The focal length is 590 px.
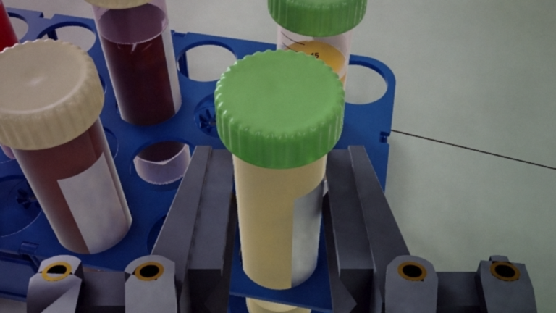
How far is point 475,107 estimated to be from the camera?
0.328m

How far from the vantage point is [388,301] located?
11.6cm

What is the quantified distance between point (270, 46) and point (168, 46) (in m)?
0.068

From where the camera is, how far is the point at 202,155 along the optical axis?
0.176 metres

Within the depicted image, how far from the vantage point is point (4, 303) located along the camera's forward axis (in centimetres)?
25.1

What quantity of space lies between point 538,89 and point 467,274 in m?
0.243

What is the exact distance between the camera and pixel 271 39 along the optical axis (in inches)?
14.29

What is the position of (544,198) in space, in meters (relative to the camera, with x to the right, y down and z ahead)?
(0.130, 0.021, 0.290)

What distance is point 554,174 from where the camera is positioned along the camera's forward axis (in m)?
0.299

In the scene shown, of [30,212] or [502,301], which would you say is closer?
[502,301]

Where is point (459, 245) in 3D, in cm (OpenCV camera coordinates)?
(8.3, 4.1, 27.2)

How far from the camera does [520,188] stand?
29.3 cm

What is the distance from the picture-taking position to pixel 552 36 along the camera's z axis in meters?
0.368

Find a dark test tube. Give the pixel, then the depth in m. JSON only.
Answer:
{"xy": [145, 77], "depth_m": 0.234}

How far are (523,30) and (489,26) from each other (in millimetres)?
21

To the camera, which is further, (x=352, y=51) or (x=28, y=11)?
(x=352, y=51)

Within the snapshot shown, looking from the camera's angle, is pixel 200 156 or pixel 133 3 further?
pixel 133 3

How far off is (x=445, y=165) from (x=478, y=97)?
5.6 centimetres
